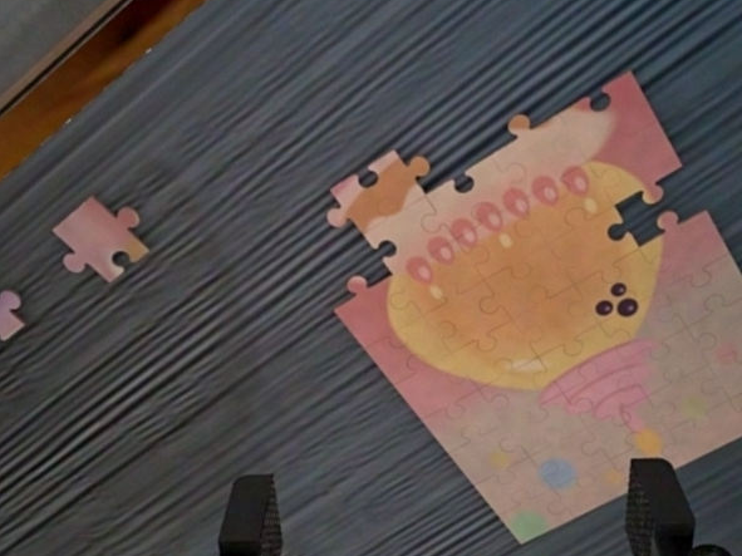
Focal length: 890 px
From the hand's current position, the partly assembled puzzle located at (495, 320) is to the right.
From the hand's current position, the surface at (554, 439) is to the right.
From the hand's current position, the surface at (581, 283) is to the right.
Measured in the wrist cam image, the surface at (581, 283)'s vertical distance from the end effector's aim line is 0.004m up.
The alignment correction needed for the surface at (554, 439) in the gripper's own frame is 0.037m right and 0.051m down.
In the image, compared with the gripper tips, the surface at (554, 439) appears higher.
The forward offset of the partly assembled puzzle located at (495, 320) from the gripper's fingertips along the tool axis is 0.086m.
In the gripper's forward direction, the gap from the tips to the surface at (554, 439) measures 0.086m.
